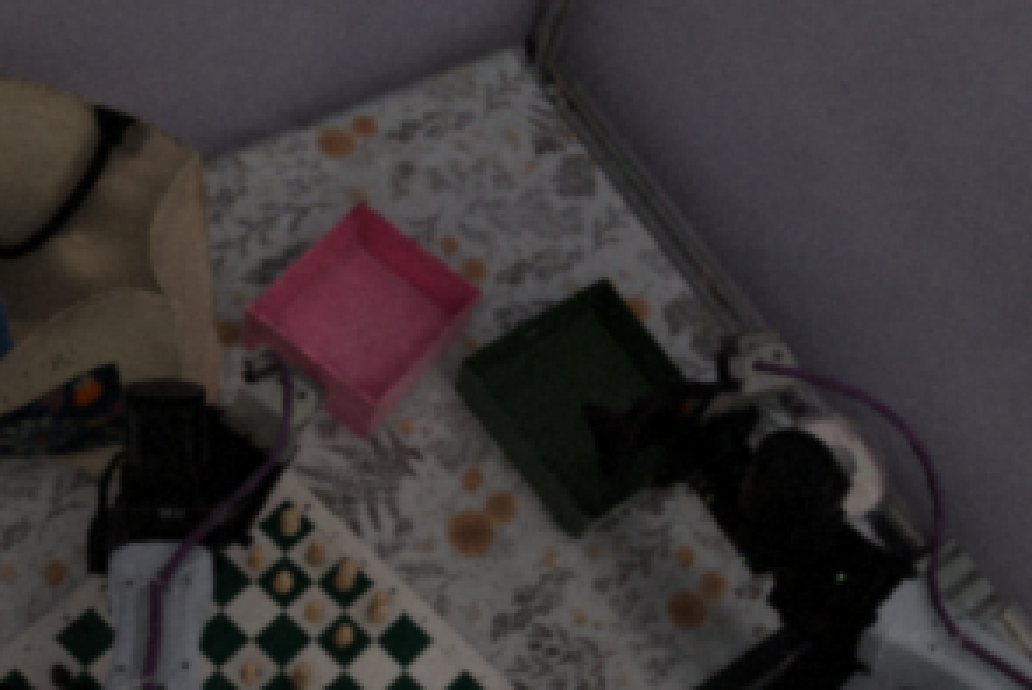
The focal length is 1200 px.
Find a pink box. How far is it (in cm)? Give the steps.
Pixel: (393, 309)
Edge pixels: (292, 266), (429, 370)
Apparent size = √((429 − 292)² + (370 − 266)²) = 172 px
Physical size ≈ 16.1 cm
Distance from the camera = focal length × physical size ÷ apparent size = 1200 × 16.1 ÷ 172 = 112.3 cm
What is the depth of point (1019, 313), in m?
1.092
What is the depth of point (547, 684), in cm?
108.7
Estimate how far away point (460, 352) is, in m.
1.200
